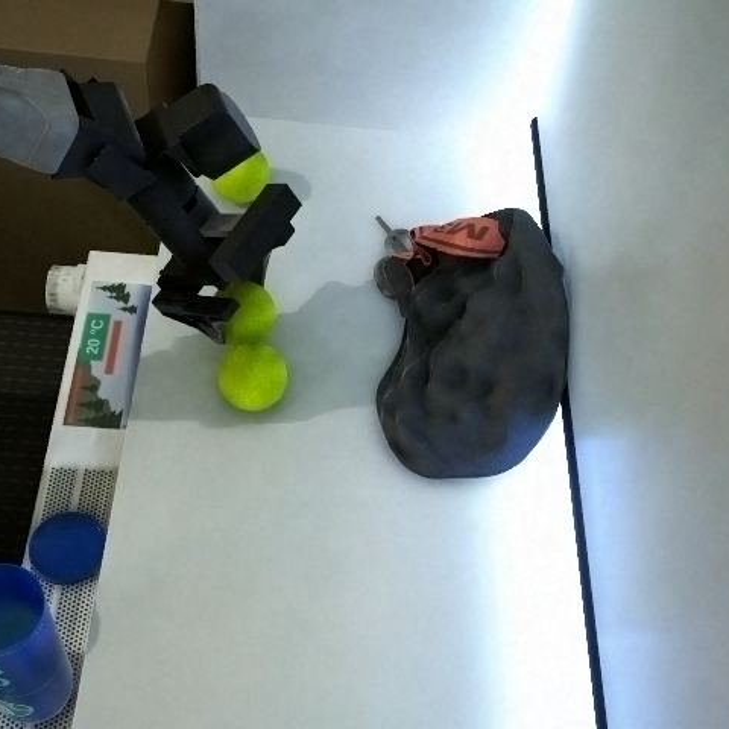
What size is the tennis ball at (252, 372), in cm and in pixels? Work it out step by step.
Real span ≈ 6.3 cm
Edge pixels: (252, 342), (252, 409)
Span in pixels = 409 − 342 = 67 px
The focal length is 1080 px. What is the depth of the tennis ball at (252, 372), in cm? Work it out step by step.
Depth = focal length × real span ÷ span in pixels = 1080 × 6.3 ÷ 67 = 101.6 cm
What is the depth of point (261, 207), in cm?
88.9
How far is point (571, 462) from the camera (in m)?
0.989
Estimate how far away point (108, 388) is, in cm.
123.3
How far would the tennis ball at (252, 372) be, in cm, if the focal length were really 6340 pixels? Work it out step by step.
Depth = focal length × real span ÷ span in pixels = 6340 × 6.3 ÷ 67 = 596.1 cm
